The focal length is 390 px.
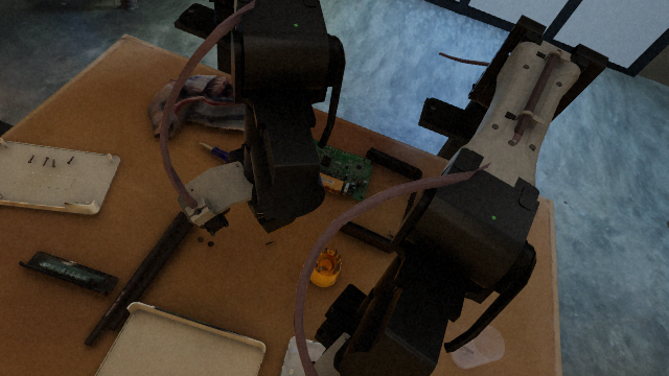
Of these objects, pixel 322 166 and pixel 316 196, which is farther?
pixel 322 166

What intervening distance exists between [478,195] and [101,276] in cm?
46.9

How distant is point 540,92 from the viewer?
316 millimetres

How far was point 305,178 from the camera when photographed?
0.30 m

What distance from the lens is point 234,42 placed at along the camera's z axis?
11.54 inches

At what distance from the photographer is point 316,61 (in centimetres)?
30.4

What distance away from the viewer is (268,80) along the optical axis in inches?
12.04

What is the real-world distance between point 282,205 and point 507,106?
0.20m

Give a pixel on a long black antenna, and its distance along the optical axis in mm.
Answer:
(186, 225), 546 mm

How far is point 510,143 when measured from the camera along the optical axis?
0.30 meters

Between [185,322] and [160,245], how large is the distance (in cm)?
11.1

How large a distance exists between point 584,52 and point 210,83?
0.56 meters

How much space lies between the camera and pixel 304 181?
30.6cm

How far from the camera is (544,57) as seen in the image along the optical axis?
352mm

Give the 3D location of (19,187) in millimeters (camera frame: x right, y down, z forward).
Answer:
(-437, -1, 535)

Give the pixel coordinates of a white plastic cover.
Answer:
(84, 187)

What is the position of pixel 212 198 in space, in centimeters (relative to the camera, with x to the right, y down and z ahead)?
(-12.8, 1.2, 40.6)

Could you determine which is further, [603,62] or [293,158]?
[603,62]
